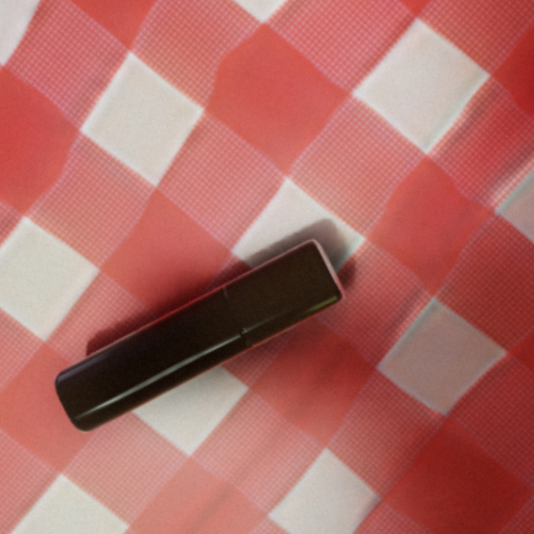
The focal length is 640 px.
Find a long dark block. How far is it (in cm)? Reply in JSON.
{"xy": [257, 294], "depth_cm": 15.3}
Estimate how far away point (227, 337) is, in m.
0.154
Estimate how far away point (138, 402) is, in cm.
15.6
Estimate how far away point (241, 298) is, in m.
0.154
